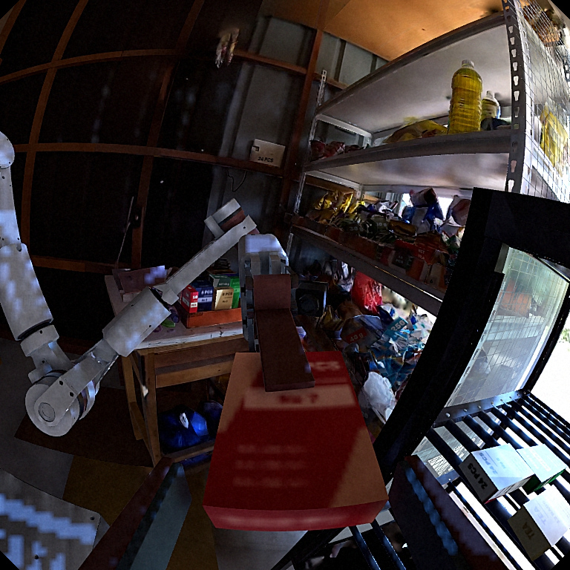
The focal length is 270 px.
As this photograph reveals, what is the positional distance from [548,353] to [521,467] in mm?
430

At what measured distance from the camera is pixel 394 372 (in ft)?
2.076

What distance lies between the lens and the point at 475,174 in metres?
0.607

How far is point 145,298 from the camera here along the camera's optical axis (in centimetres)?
32.8

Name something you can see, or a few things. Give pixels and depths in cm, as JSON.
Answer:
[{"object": "shelving rack", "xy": [479, 164], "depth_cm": 51.2}, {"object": "cardboard box", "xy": [272, 151], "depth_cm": 132.9}, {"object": "teal snack packet", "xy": [378, 349], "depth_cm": 68.5}, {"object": "red box", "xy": [268, 445], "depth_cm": 7.9}, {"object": "yellow oil bottle", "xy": [461, 122], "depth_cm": 42.2}]

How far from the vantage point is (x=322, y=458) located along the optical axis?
73mm

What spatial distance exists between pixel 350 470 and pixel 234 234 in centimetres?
35.0

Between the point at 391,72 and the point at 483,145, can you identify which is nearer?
the point at 483,145

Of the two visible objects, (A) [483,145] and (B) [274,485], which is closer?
(B) [274,485]

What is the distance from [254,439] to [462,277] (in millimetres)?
222

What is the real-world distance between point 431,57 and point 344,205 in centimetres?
91.6

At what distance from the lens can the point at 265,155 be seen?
4.344 feet

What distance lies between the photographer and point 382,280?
660 millimetres

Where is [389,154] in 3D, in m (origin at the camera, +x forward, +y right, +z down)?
(0.665, 0.298, -0.374)

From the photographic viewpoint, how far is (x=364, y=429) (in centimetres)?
8.4

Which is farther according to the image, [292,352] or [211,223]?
[211,223]

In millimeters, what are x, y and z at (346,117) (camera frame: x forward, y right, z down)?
(1248, 340, -917)

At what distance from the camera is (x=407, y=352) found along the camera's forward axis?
0.630 meters
